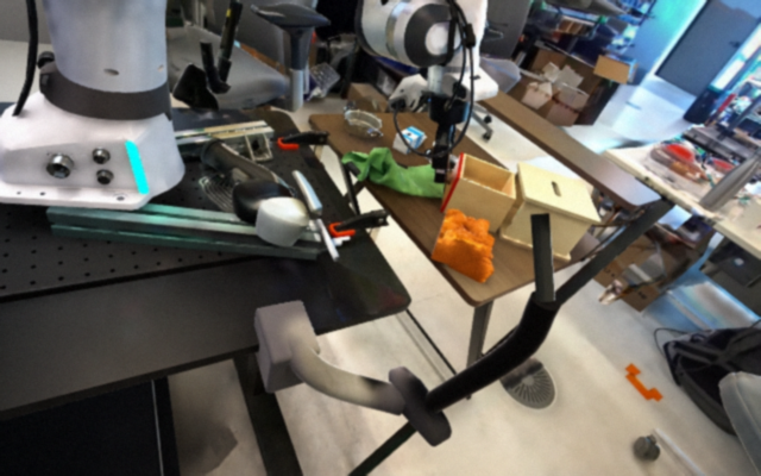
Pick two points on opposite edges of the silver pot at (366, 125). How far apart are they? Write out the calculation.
True span ≈ 9.0 cm
Endpoints: (343, 118), (380, 128)
Span in the image = √((380 - 343)² + (128 - 118)²) = 38 px
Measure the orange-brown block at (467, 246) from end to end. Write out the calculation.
True span ≈ 10.7 cm
Endpoints: (458, 272), (478, 219)
Span in the image = √((478 - 458)² + (272 - 219)²) = 57 px
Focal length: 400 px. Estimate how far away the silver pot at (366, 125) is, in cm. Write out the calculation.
Distance from the camera = focal length × true span / span in the image = 400 × 9.0 / 38 = 94.7 cm
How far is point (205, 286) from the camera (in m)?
0.523
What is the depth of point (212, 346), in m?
0.464
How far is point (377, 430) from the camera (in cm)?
117.4
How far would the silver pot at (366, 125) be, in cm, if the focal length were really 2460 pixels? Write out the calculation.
Distance from the camera = focal length × true span / span in the image = 2460 × 9.0 / 38 = 582.6 cm
